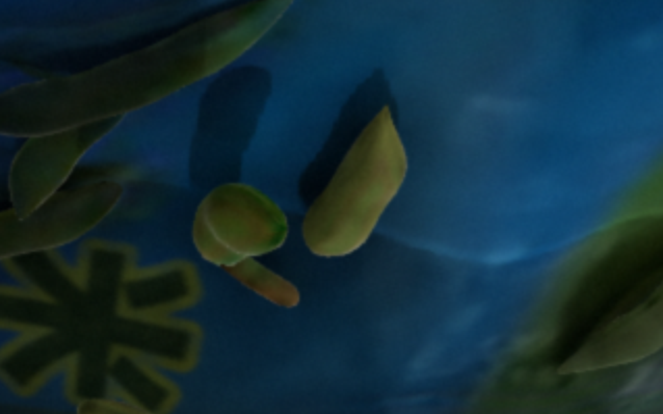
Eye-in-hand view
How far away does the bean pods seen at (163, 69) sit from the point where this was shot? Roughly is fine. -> 13 cm
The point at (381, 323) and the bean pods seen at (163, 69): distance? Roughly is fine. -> 8 cm
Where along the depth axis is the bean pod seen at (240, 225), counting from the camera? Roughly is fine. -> 14 cm
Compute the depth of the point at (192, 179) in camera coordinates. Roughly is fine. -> 17 cm
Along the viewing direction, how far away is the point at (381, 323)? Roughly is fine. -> 19 cm
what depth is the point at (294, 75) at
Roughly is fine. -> 15 cm
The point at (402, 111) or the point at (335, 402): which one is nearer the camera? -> the point at (402, 111)
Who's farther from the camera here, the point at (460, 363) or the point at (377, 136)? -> the point at (460, 363)
